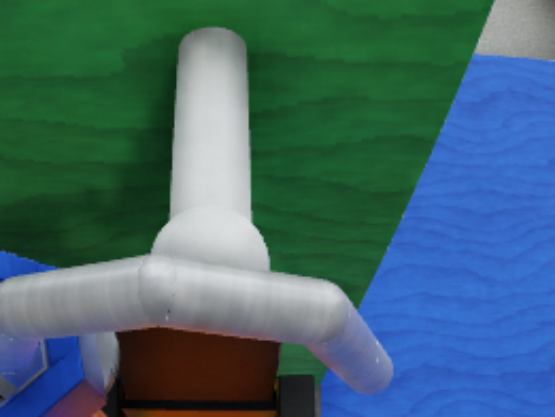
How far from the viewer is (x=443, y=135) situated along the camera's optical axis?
0.248 metres

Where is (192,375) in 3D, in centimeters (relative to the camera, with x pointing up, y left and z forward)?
(-2.5, 1.2, 9.5)

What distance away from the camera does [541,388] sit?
22.6cm

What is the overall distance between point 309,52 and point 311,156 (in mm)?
22

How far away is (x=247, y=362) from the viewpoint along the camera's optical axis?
0.092 meters

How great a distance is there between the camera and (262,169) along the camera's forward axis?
0.320ft

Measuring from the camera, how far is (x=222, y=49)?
0.229 ft

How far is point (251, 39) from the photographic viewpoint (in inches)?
2.89

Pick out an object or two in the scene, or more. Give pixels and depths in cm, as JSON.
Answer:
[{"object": "ring", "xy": [79, 379], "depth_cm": 5.8}, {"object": "orange black gadget", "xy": [224, 396], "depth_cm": 10.1}]

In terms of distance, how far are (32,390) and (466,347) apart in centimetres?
19.7

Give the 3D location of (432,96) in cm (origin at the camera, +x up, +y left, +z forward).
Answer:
(1.5, -2.1, 8.4)

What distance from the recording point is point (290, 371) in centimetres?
19.7

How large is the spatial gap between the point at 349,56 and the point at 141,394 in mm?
61

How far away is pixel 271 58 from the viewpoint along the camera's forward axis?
0.076m
